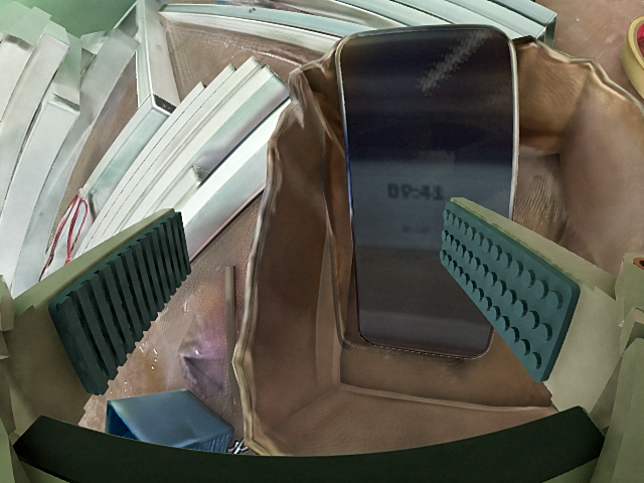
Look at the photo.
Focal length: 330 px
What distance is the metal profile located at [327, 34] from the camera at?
23 cm
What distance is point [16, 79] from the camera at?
26 cm
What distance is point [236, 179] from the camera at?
25 cm
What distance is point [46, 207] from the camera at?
41 cm
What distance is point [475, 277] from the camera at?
7 cm
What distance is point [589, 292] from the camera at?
4 cm
